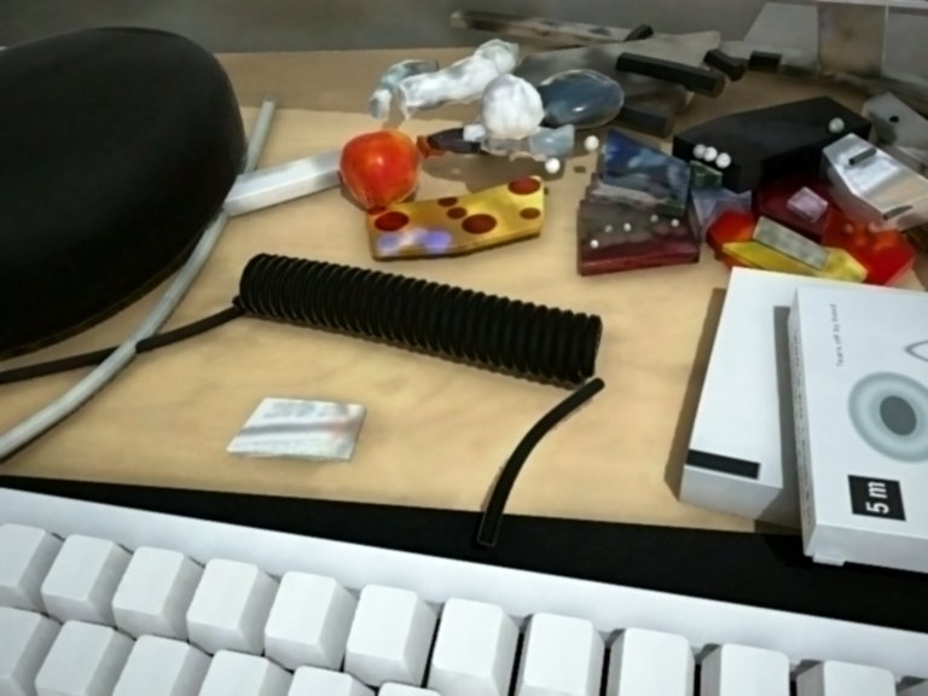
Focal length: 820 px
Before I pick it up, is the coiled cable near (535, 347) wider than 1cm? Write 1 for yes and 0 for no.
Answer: 1
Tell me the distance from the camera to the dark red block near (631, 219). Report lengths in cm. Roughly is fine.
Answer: 34cm.
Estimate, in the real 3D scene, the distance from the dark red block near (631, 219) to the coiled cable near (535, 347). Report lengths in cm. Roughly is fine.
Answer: 10cm.
